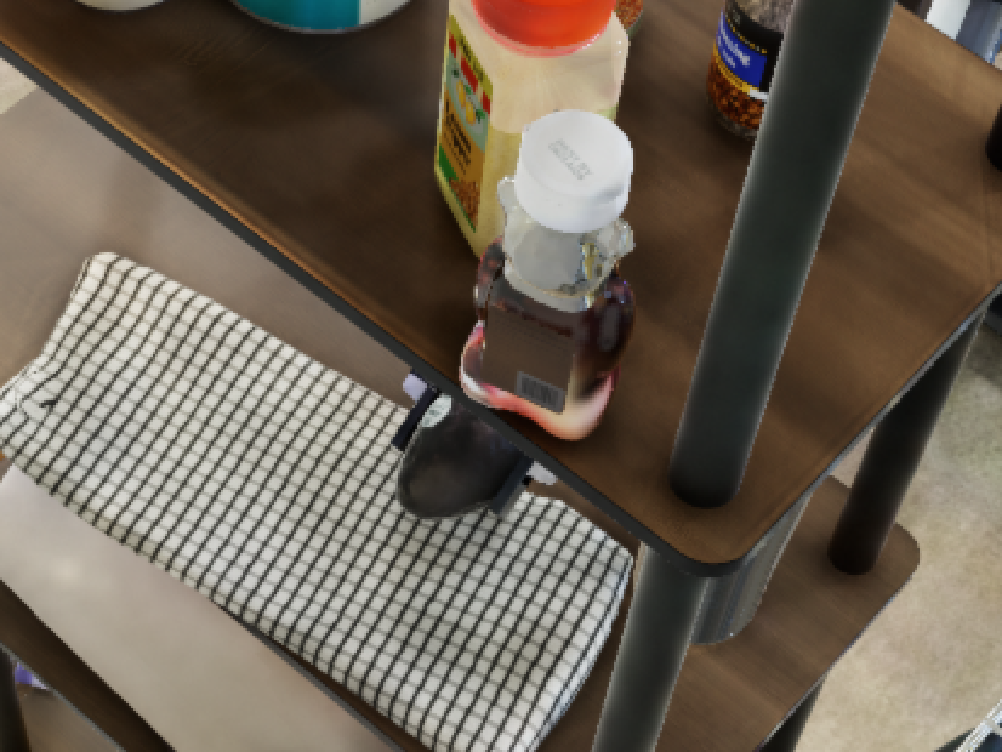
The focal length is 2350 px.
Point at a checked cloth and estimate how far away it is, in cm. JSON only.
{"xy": [188, 377], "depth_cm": 133.1}
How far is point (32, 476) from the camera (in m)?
1.297
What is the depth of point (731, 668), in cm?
128.6
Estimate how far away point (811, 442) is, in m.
0.943
